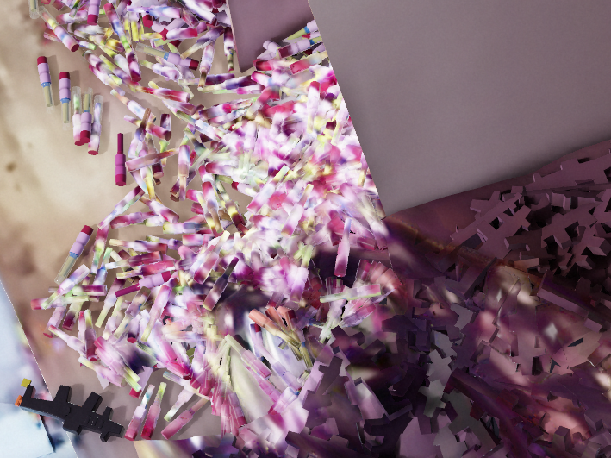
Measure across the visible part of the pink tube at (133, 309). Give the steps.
Physical size ≈ 5.7 cm
Opposite edges: (115, 338), (147, 288)
Size in pixels = √((147 - 115)² + (338 - 288)²) = 59 px
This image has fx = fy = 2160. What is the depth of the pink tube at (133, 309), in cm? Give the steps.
Distance = focal length · physical size / size in pixels = 2160 · 5.7 / 59 = 208.7 cm
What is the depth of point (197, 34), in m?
2.19
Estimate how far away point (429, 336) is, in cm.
195.2
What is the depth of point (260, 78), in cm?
214.3
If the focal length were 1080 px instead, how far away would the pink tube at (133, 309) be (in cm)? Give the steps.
Distance = focal length · physical size / size in pixels = 1080 · 5.7 / 59 = 104.3 cm
